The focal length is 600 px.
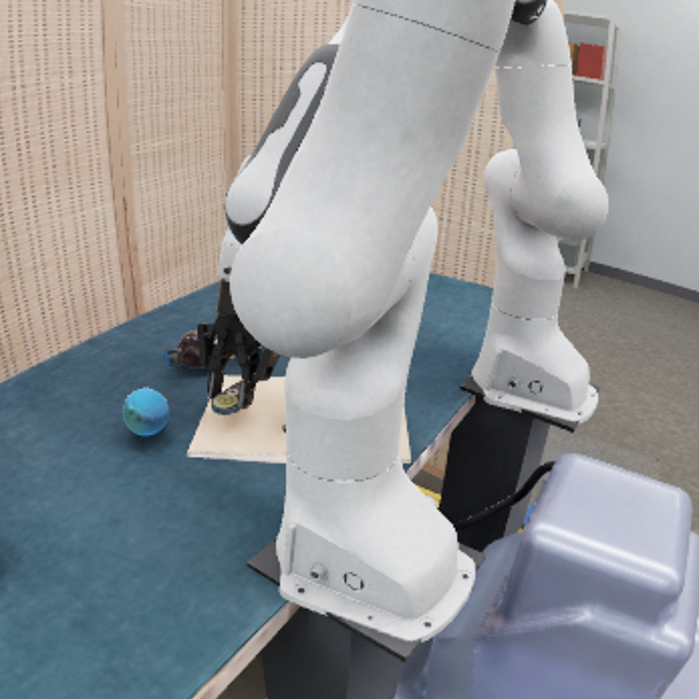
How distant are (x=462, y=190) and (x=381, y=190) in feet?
3.80

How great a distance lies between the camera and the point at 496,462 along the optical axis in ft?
3.26

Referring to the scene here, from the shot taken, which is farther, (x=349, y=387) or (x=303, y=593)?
(x=303, y=593)

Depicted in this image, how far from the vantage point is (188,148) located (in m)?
1.59

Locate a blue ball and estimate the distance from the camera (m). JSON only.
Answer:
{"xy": [154, 415], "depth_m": 0.785}

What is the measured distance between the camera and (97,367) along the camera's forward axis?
1.00 m

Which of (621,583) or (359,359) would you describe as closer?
(359,359)

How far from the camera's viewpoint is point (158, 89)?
1407mm

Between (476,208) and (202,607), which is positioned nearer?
(202,607)

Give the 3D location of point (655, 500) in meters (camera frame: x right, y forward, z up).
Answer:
(0.394, 0.675, -0.184)

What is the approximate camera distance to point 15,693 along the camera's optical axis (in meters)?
0.42

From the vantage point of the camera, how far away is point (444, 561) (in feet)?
1.79

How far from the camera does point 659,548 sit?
0.60 metres

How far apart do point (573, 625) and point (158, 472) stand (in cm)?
55.9

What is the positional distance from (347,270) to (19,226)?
1.08 meters

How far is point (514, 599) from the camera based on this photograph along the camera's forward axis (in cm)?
67.3

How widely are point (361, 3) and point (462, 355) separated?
0.79 m

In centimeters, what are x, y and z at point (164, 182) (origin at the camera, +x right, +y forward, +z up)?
(-49.7, 152.4, 46.1)
